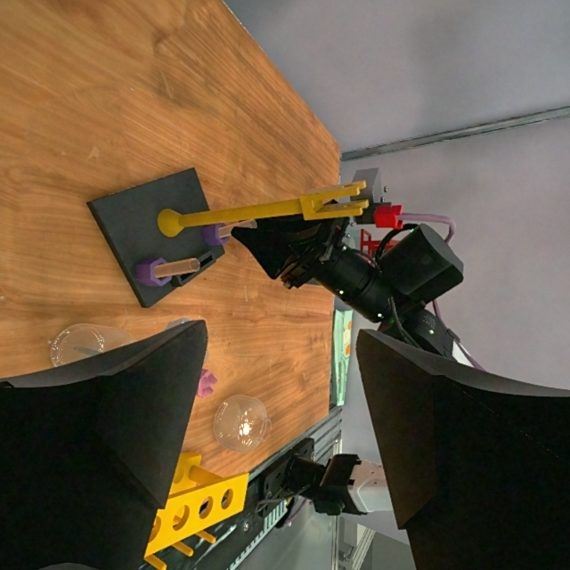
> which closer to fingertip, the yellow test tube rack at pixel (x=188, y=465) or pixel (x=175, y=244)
It would be pixel (x=175, y=244).
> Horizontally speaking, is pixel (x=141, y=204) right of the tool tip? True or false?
False.
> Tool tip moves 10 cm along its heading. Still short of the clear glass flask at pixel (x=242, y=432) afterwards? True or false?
False.
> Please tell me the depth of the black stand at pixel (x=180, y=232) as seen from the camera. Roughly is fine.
It's roughly 38 cm from the lens.
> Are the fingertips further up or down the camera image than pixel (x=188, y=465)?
The fingertips are further up in the camera image.
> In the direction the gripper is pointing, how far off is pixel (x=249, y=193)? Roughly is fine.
About 39 cm, forward only.
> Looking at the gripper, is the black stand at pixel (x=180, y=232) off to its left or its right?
Confirmed: left.
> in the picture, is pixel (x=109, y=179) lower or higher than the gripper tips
Pixel (x=109, y=179) is higher in the picture.
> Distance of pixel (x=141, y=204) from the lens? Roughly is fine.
Its depth is about 33 cm.
